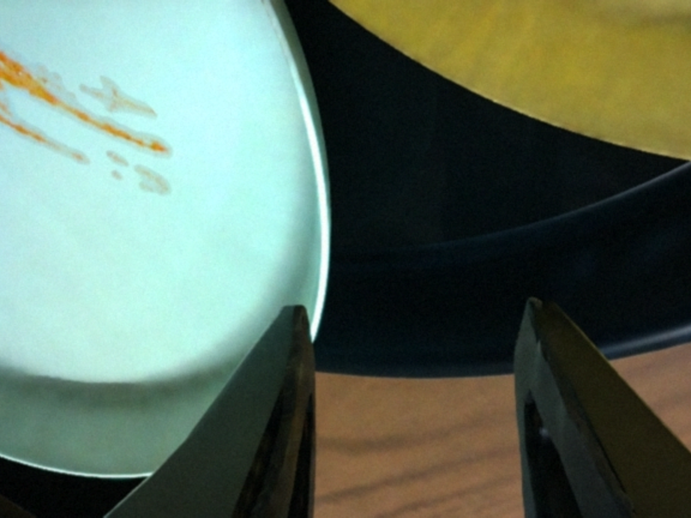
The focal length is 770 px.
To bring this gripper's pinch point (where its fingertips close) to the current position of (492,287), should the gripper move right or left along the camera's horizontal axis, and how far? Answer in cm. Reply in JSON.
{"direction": "right", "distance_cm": 2.1}

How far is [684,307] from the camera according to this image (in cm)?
12.9

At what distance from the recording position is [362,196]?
0.170 meters

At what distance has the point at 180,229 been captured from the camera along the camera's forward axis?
0.175 m

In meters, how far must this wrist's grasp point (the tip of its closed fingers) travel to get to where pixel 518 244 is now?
0.063

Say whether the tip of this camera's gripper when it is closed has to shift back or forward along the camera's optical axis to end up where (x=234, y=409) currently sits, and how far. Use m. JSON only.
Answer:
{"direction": "back", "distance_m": 0.028}

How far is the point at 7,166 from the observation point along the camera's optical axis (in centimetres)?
18.4

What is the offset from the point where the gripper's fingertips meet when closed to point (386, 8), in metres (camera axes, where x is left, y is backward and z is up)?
(0.004, -0.007, 0.047)

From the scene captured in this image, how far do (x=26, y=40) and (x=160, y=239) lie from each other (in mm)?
50

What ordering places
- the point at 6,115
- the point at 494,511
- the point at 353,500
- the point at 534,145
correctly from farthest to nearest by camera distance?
the point at 353,500 → the point at 494,511 → the point at 6,115 → the point at 534,145

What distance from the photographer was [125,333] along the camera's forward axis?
0.661 feet

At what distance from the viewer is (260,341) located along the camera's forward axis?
0.291 feet

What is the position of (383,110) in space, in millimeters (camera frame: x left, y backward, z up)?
(-7, -152, 29)

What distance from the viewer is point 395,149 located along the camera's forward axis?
15.7 centimetres

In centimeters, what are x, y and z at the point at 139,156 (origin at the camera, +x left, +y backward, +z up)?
(4.4, -16.8, 2.2)

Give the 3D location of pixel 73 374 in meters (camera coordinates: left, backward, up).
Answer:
(0.075, -0.218, -0.032)

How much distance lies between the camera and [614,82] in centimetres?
10.3

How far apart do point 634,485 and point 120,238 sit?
14.6 centimetres

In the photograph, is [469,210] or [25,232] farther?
[25,232]

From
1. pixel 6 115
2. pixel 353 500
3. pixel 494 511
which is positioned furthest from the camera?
pixel 353 500

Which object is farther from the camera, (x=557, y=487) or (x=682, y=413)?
(x=682, y=413)

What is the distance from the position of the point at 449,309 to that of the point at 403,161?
0.034m

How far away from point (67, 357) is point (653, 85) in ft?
0.561

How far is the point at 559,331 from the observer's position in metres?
0.086

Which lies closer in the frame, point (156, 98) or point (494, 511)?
point (156, 98)

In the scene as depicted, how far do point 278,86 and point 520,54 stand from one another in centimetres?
5.5

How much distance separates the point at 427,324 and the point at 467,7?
76mm
